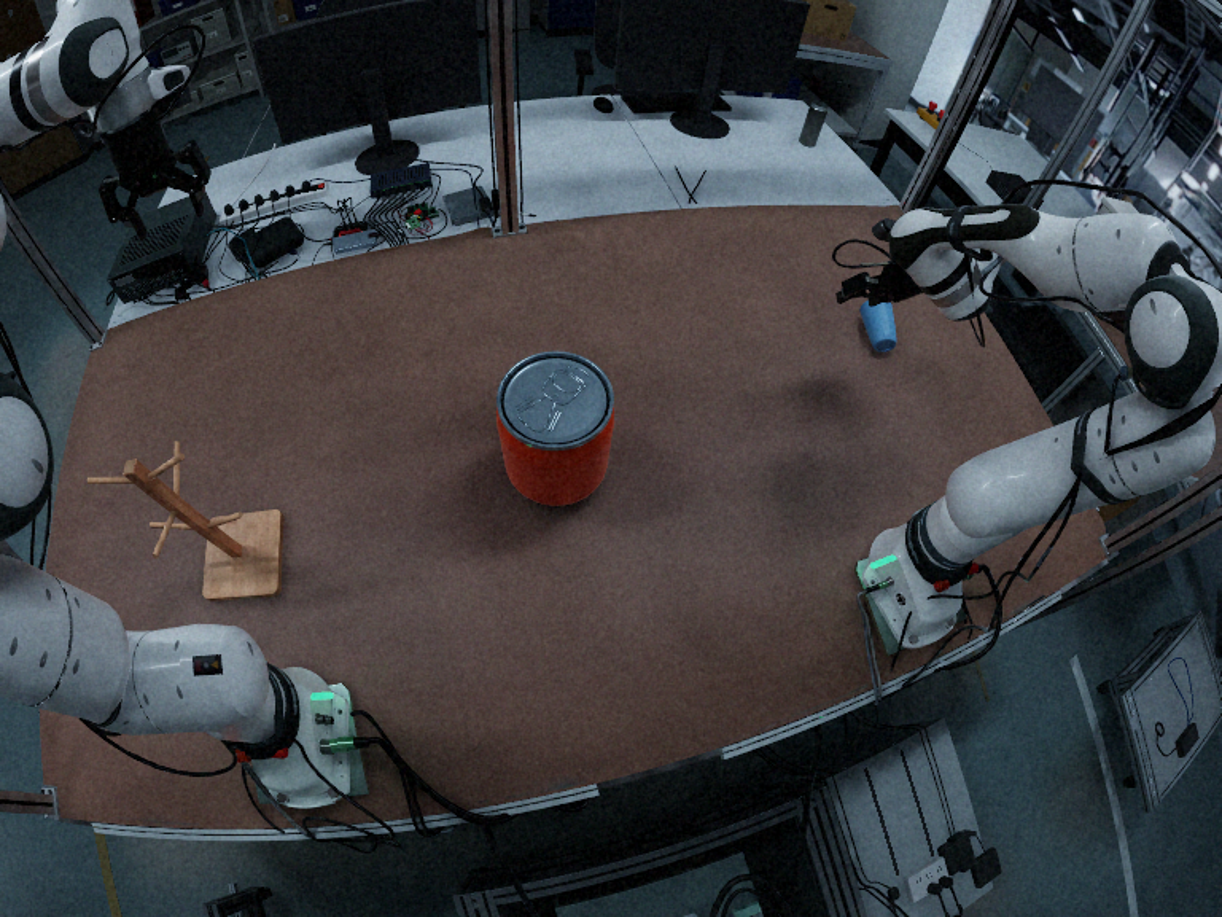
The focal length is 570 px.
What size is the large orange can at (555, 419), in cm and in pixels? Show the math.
Physical span ≈ 24.2 cm
Edge pixels: (555, 352), (555, 505)
Span in the image = 505 − 352 = 153 px
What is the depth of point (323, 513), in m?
0.899
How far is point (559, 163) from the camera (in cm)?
144.4
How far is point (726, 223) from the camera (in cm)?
134.9
